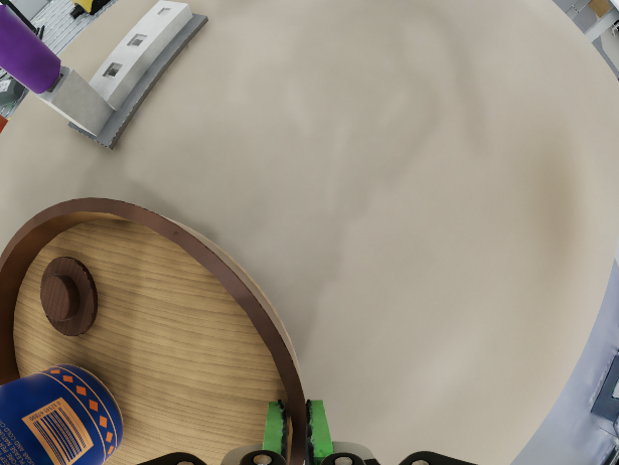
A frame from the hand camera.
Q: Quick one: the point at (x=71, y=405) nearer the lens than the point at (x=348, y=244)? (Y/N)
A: Y
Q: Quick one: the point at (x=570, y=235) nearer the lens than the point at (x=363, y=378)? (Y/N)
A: N
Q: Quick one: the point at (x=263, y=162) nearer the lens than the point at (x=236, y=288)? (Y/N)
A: N
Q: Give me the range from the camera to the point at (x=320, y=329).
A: 15.7cm
